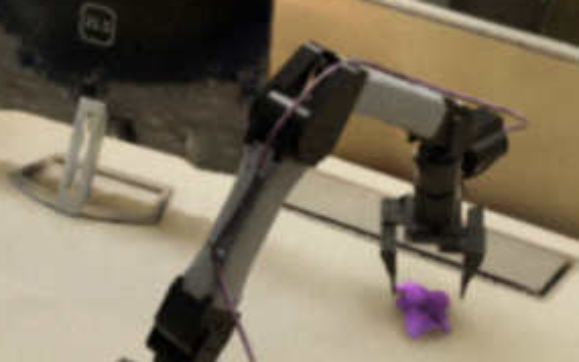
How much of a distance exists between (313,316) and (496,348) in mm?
243

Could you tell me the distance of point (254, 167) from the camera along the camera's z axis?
2189 mm

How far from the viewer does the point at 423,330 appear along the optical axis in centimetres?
246.1

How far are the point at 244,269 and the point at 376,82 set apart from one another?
26.7 cm

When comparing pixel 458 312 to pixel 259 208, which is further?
pixel 458 312

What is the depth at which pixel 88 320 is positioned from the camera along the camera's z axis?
8.029ft

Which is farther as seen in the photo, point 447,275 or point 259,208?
point 447,275

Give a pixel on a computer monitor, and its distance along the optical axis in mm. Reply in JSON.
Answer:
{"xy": [84, 25], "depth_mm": 2616}

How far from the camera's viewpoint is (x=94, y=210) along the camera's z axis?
267.0 centimetres

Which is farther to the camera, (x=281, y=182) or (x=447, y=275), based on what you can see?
(x=447, y=275)

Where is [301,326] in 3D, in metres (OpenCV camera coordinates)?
(0.016, 0.189, 2.469)

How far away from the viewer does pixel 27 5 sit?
2.644 m

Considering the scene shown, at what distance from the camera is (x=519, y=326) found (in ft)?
8.216

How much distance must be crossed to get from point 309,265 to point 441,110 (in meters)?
0.381

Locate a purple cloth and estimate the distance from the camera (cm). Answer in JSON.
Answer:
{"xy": [415, 310], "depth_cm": 249.5}

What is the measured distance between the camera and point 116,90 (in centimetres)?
263.1

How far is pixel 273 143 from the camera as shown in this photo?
2223 mm

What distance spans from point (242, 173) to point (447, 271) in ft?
1.679

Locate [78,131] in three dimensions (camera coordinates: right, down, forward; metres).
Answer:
(-0.294, -0.069, 2.661)
